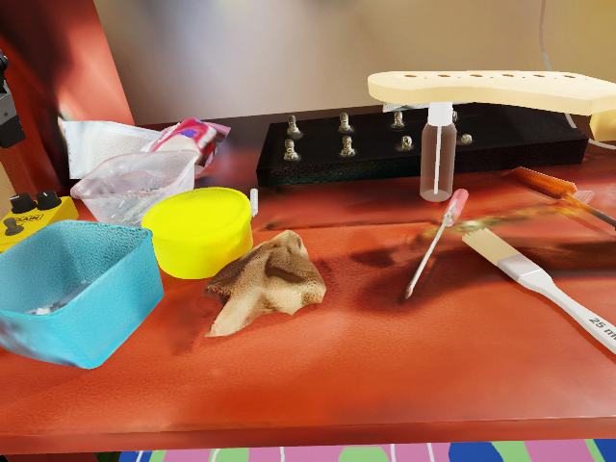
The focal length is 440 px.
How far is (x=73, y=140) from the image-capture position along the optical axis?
58.0 centimetres

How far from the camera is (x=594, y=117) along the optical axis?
13.24 inches

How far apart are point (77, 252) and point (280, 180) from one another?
229 mm

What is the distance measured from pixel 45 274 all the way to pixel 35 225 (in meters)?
0.100

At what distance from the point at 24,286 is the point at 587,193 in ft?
1.618

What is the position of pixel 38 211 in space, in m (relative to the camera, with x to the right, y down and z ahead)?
(-0.282, -0.021, 0.464)

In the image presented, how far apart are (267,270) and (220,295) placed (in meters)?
0.040

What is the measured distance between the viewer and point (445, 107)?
0.405 metres

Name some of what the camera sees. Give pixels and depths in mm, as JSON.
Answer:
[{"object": "long black box", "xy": [396, 155], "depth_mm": 498}, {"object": "blue tub", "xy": [125, 258], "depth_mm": 308}, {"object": "pale guitar headstock", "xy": [452, 87], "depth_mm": 293}, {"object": "brown cloth", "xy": [274, 289], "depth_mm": 327}, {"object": "flat paintbrush", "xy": [531, 280], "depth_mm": 327}]

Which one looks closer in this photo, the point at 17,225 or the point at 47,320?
the point at 47,320

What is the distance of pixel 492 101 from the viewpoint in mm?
298

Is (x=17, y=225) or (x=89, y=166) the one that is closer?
(x=17, y=225)

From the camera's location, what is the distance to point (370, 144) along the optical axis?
0.525m

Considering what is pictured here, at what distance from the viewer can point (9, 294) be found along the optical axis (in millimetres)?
336

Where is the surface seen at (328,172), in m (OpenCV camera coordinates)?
(0.024, -0.067, 0.510)

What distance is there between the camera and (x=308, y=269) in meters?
0.355

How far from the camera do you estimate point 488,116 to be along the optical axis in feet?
1.781
